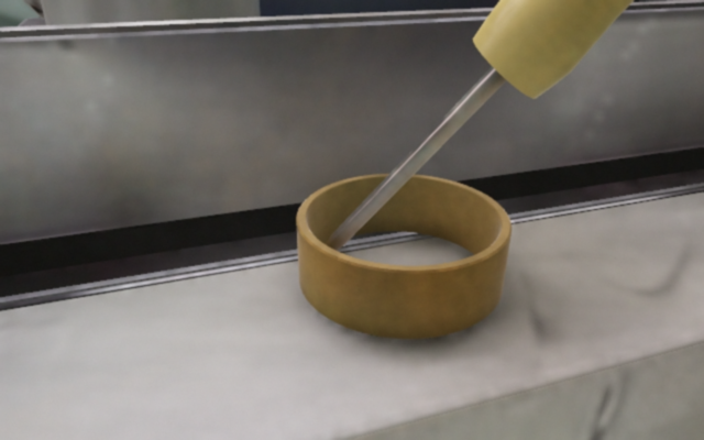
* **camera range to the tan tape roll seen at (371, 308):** 16.1 cm
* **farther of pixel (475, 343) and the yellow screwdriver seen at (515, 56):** pixel (475, 343)
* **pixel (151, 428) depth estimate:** 13.5 cm
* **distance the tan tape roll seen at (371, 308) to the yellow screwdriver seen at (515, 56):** 7.7 cm
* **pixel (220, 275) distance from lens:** 19.5 cm
